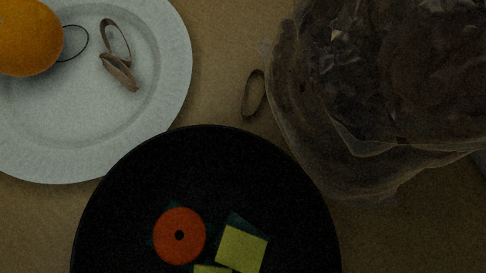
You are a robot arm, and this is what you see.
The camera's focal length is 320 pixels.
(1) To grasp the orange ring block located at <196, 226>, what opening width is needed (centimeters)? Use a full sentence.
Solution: To fit around the orange ring block located at <196, 226>, the fingers should spread 4 centimeters.
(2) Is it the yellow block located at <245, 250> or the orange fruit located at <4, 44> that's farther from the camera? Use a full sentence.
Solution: Looking at the yellow block located at <245, 250> and the orange fruit located at <4, 44>, the one further back is the orange fruit.
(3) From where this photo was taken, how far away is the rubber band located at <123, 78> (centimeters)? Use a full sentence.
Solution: Looking through the camera, the rubber band located at <123, 78> is about 32 centimeters away.
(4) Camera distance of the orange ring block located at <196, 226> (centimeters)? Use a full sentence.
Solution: In camera coordinates, the orange ring block located at <196, 226> has a depth of 23 centimeters.
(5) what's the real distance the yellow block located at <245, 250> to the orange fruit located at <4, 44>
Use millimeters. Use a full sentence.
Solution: The Euclidean distance from the yellow block located at <245, 250> to the orange fruit located at <4, 44> measures 257 millimeters.
